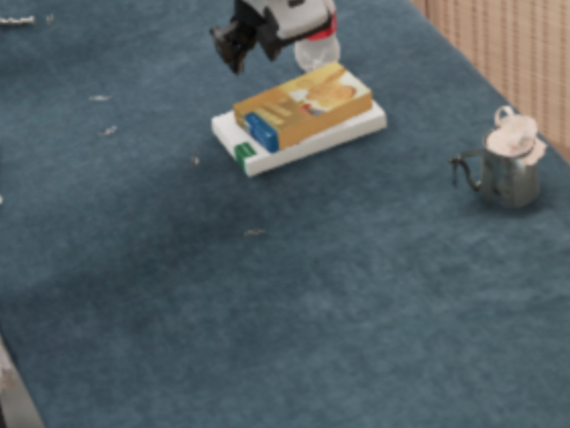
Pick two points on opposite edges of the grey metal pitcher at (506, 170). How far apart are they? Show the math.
True size ≈ 10.6 cm
Opposite edges: (462, 151), (539, 184)
Size in the image = √((539 - 462)² + (184 - 151)²) = 84 px
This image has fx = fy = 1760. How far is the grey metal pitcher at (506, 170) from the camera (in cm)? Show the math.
Depth = focal length · true size / size in the image = 1760 · 10.6 / 84 = 222.1 cm
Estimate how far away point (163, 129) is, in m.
2.292
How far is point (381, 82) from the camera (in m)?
2.347
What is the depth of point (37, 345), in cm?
198.1
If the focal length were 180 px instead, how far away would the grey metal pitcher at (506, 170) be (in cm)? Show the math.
Depth = focal length · true size / size in the image = 180 · 10.6 / 84 = 22.7 cm
